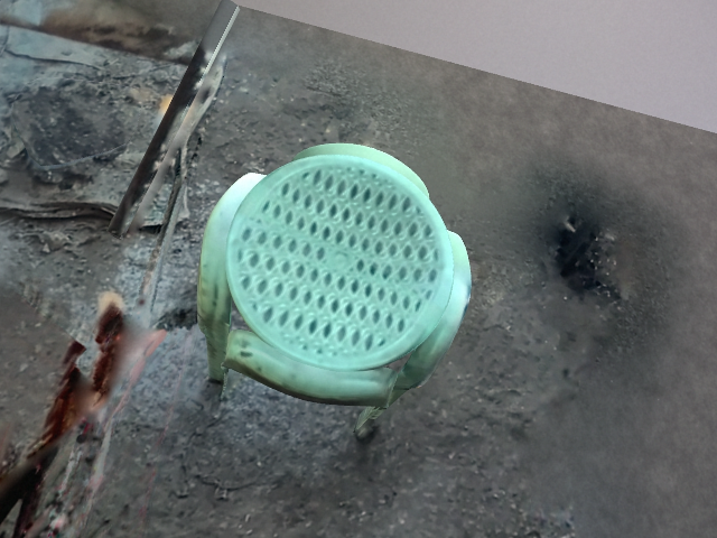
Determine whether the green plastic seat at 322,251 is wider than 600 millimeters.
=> no
